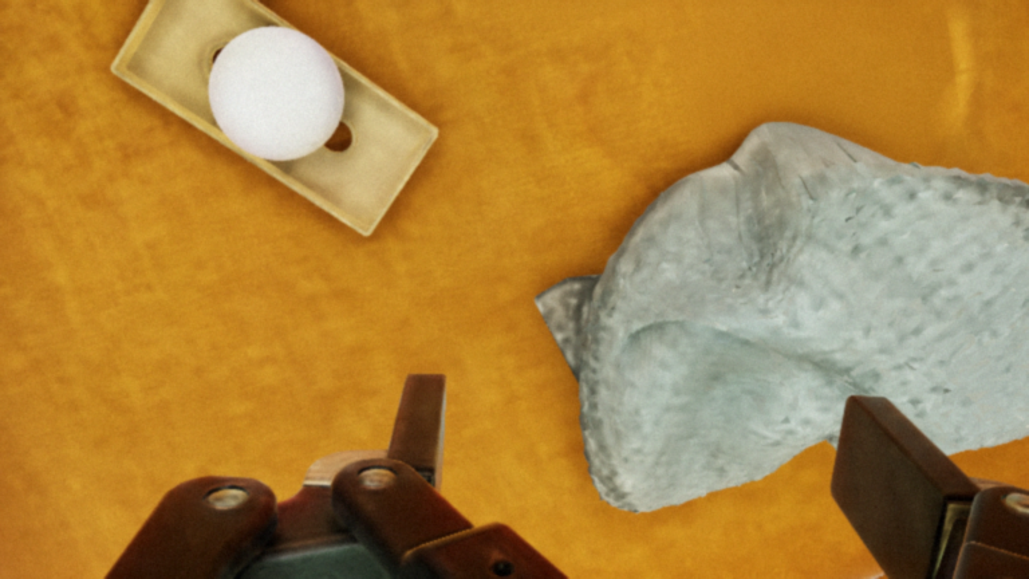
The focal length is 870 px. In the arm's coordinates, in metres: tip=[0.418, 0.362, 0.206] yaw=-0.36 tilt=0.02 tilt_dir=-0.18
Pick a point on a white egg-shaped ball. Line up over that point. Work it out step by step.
White egg-shaped ball: pixel (265, 113)
Where the gripper would land: (572, 262)
Error right in the image ≈ -0.089 m
Error up in the image ≈ 0.046 m
Image right, in the arm's axes = (cos(yaw), sin(yaw)) = (cos(-0.36), sin(-0.36)) = (0.936, -0.352)
Image up, in the arm's axes = (-sin(yaw), cos(yaw)) = (0.352, 0.936)
Move = error right × image right + error up × image up = -0.089 × (0.936, -0.352) + 0.046 × (0.352, 0.936) = (-0.067, 0.074) m
New position = tip + move = (0.418, 0.362) + (-0.067, 0.074) = (0.351, 0.436) m
Length of the move = √((-0.067)² + 0.074²) = 0.100 m
Lined up to begin with (within 0.02 m)? 0.100 ≥ 0.02, so no
